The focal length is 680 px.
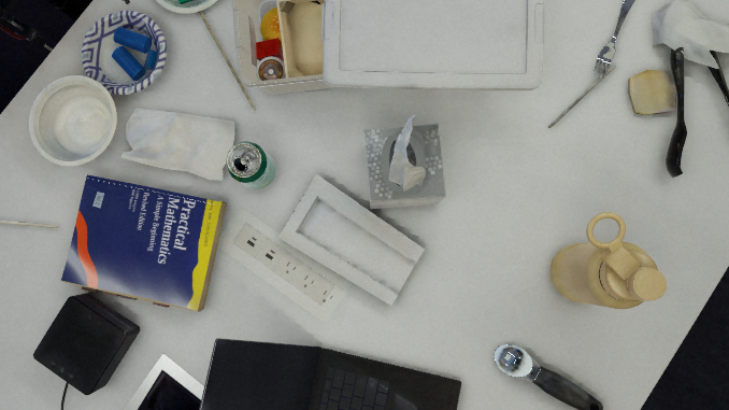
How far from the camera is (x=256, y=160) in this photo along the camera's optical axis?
104.1 cm

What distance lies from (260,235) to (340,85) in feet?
0.953

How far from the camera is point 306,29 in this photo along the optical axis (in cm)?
113.7

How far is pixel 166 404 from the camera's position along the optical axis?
112.7 centimetres

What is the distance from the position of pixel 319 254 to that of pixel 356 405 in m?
0.246

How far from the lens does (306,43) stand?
3.745ft

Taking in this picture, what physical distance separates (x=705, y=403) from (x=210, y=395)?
141.6cm

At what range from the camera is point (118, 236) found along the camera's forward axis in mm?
1109

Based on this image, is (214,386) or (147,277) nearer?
(214,386)

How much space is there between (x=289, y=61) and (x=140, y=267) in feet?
1.372

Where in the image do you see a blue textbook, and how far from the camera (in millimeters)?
(147,234), 1108 millimeters

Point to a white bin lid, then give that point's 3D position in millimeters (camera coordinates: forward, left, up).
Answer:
(470, 33), at (1055, -160, 261)

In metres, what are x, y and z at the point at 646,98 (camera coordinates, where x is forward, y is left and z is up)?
(1.146, -0.453, 0.173)

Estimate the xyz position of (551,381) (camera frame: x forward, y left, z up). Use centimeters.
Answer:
(109.4, -28.4, -27.0)

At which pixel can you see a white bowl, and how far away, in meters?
[62, 110], 1.163 meters

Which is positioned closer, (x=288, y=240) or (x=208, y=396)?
(x=208, y=396)

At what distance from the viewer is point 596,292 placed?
939mm

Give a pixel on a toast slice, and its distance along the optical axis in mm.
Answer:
[645,86], 1148 mm

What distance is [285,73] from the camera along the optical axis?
1.098m

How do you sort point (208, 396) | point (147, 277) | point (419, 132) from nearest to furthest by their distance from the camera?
1. point (208, 396)
2. point (419, 132)
3. point (147, 277)

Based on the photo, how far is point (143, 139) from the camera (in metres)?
1.149

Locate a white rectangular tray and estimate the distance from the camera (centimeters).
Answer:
(337, 224), 113.7 centimeters
